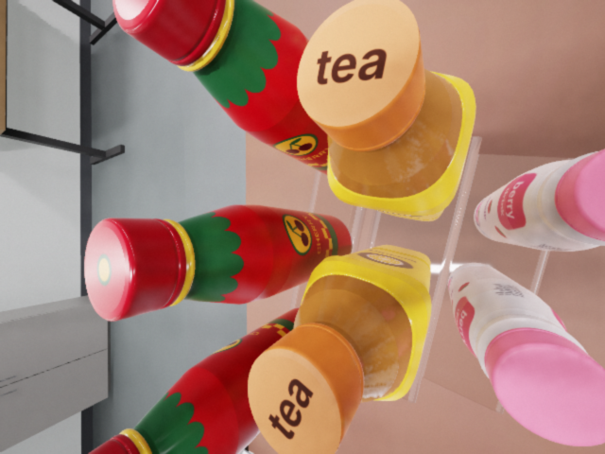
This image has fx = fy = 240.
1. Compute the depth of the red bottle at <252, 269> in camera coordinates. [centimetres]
Around 11.0 cm.
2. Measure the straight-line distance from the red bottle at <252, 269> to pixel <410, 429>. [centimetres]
Around 38.4 cm.
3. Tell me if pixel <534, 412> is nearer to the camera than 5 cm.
No.
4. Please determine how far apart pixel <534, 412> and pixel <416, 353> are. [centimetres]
Around 5.3 cm.
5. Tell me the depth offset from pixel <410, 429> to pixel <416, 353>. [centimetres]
Around -23.0 cm.
